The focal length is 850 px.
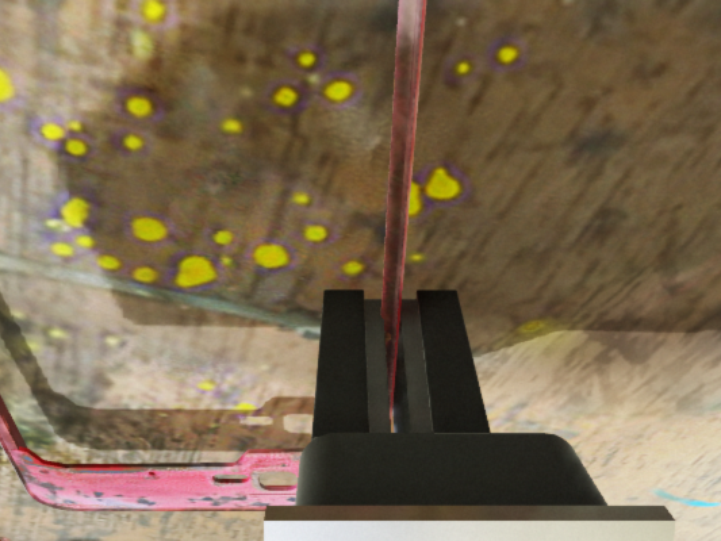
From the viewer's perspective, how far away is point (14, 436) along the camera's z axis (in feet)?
0.546

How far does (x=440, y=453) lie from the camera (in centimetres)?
6.9

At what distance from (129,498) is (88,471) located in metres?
0.013

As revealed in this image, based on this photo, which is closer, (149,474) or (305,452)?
(305,452)

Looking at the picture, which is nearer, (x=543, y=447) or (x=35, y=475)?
(x=543, y=447)

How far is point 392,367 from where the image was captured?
14.5 centimetres

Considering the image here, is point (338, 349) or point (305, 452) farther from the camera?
point (338, 349)

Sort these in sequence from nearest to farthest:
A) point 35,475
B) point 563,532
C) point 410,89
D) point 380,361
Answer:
point 563,532
point 410,89
point 380,361
point 35,475

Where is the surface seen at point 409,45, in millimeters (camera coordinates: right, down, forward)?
(6, -26, 100)

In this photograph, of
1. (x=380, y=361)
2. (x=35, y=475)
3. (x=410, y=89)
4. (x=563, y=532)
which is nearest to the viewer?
(x=563, y=532)

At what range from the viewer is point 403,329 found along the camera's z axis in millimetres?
134

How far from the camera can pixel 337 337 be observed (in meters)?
0.131

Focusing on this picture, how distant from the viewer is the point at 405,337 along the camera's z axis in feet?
0.436

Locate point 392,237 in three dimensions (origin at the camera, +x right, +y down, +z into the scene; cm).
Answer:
(0.5, -0.5, 12.3)

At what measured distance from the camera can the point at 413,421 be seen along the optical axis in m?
0.119

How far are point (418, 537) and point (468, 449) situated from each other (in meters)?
0.015

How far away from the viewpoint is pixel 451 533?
5.6 cm

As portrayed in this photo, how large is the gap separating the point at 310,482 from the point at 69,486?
12.6cm

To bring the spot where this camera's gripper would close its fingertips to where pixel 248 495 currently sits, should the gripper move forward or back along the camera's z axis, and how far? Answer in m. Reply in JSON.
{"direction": "forward", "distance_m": 0.030}

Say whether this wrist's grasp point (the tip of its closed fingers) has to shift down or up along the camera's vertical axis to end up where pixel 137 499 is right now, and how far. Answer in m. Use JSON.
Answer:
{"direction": "down", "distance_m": 0.034}

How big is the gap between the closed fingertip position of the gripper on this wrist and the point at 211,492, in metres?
0.056

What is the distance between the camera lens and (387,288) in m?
0.131

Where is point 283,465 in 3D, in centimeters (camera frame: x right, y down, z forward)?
(-1.5, 3.9, 17.0)

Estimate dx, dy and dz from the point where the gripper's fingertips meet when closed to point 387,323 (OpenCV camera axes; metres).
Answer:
(0.000, -0.006, -0.012)
